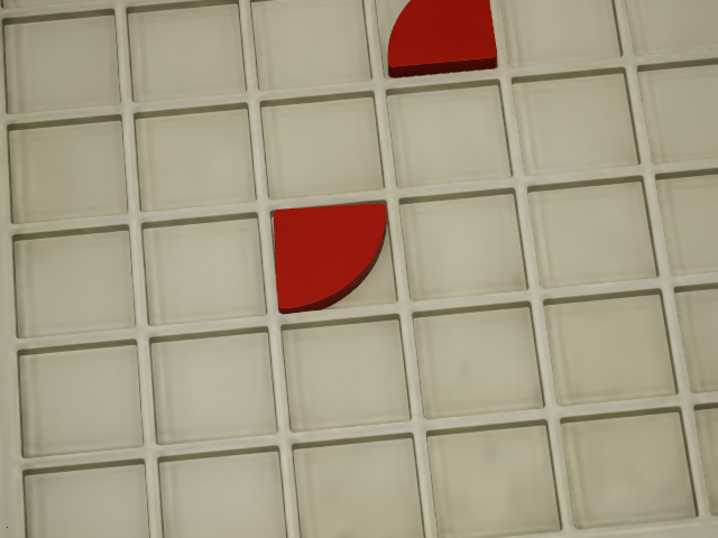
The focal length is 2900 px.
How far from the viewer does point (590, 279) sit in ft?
2.14

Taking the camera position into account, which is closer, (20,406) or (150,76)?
(20,406)

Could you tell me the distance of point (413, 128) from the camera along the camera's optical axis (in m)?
0.67

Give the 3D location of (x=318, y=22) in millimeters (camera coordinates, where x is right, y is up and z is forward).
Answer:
(-10, 58, 686)

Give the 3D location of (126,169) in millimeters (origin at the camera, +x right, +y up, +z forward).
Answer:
(-53, 23, 664)

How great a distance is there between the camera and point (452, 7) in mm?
681

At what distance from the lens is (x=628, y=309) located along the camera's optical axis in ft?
2.12

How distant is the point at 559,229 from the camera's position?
65.8 cm

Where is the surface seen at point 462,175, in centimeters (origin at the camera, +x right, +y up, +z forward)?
(2.4, 2.1, 66.5)

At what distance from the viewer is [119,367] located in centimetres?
64.3

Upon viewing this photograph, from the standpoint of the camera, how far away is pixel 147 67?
681 mm

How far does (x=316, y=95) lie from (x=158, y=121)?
37mm

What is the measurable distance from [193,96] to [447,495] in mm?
117

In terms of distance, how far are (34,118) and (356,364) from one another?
9.8 cm

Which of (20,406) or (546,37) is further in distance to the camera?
(546,37)

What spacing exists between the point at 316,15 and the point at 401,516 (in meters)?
0.13

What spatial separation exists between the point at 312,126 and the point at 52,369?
85mm

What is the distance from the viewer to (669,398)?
2.080 ft

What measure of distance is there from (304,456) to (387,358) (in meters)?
0.03

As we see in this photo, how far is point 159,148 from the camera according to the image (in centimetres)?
67.0
